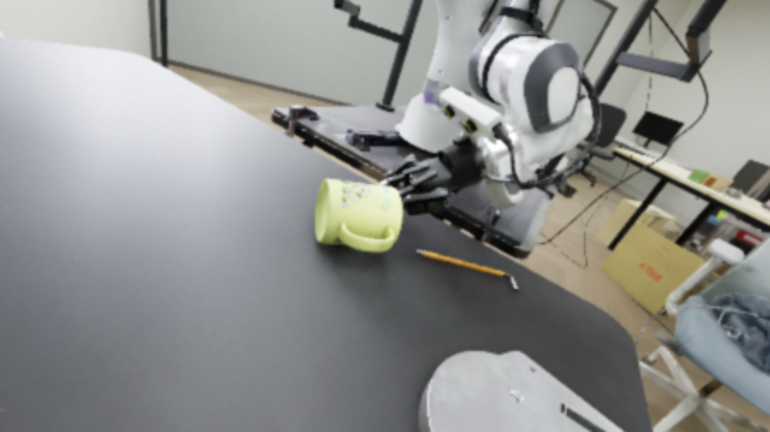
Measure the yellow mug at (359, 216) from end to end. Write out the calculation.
Actual span: about 12.0 cm
Endpoints: (315, 210), (401, 222)
Apparent span = sqrt((401 - 315)^2 + (222 - 210)^2) = 87 px
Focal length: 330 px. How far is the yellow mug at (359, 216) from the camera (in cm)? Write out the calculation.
Distance = focal length * actual span / apparent span = 330 * 12.0 / 87 = 45.5 cm
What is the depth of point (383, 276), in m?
0.422
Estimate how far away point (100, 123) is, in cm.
52.4
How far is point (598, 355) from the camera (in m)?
0.423
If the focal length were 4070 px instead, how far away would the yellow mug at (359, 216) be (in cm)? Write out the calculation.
Distance = focal length * actual span / apparent span = 4070 * 12.0 / 87 = 561.4 cm
